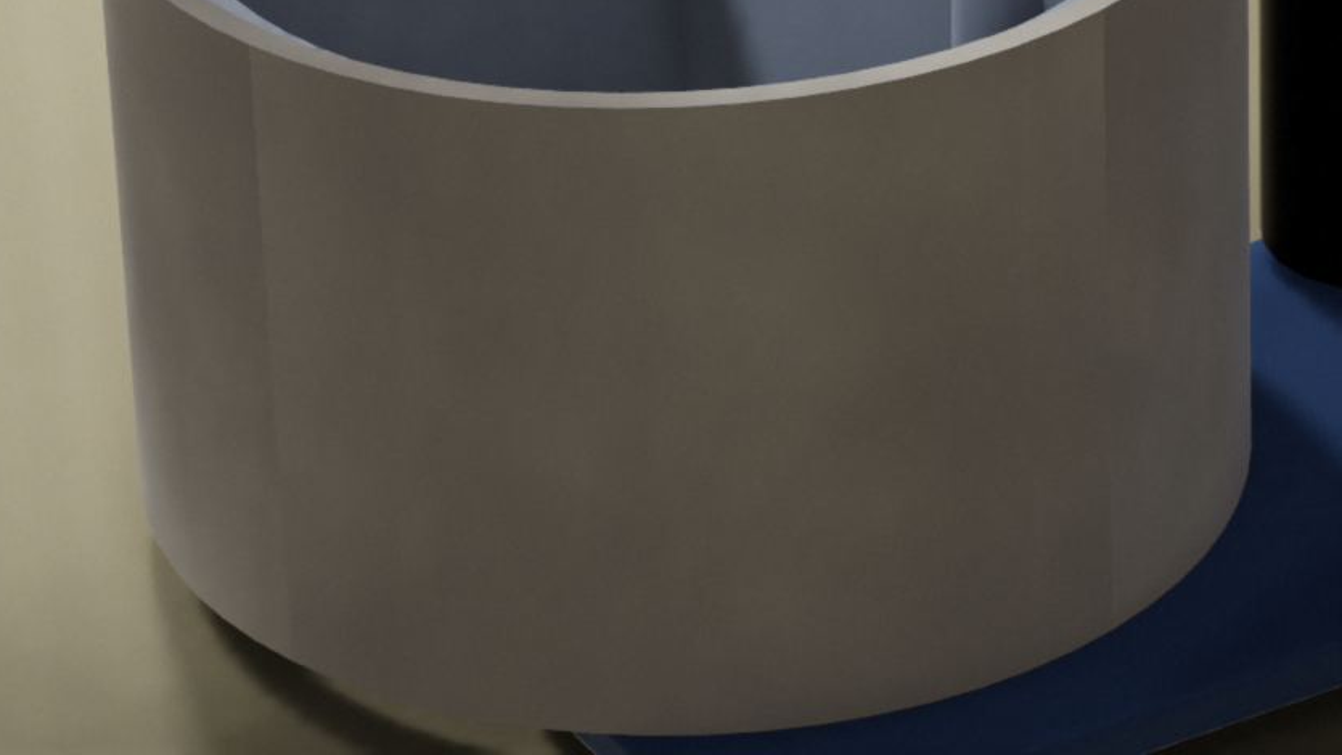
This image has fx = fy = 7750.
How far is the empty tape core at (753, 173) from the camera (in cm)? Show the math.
Real size ≈ 7.8 cm
Edges: (117, 184), (1248, 166)
Size in pixels = sqrt((1248 - 117)^2 + (184 - 166)^2) = 1131 px
Depth = focal length * real size / size in pixels = 7750 * 7.8 / 1131 = 53.4 cm
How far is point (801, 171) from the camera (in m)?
0.508
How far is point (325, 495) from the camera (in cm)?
52.9
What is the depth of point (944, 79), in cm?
50.8
